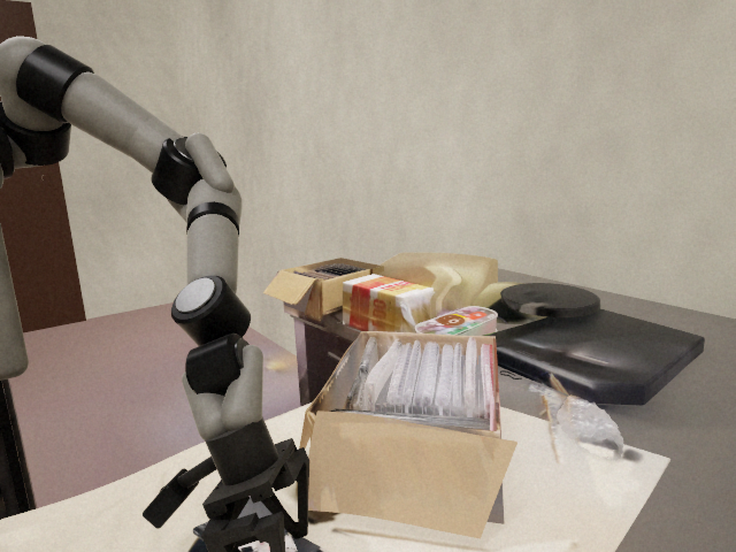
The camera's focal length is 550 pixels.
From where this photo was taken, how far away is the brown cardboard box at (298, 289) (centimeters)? 125.3 cm
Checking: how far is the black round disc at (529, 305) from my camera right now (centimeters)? 113.8 cm
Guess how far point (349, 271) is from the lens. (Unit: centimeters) 134.6 cm
